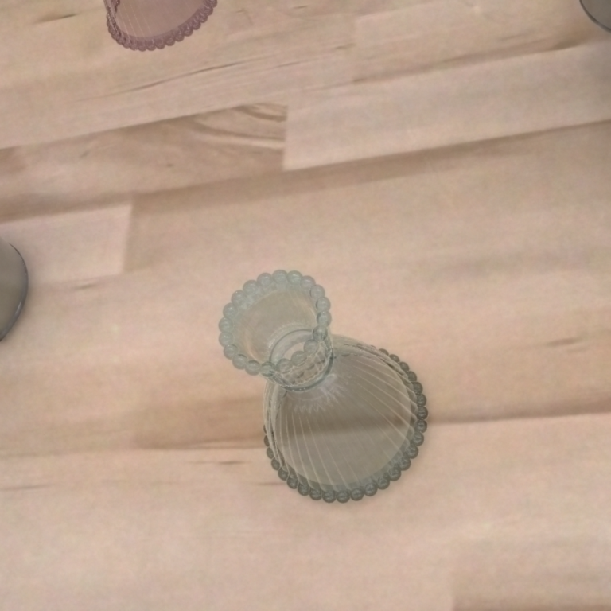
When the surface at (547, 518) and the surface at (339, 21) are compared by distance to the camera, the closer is the surface at (547, 518).
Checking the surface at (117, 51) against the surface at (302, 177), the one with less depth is the surface at (302, 177).
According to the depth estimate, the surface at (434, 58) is 51.1 centimeters from the camera.
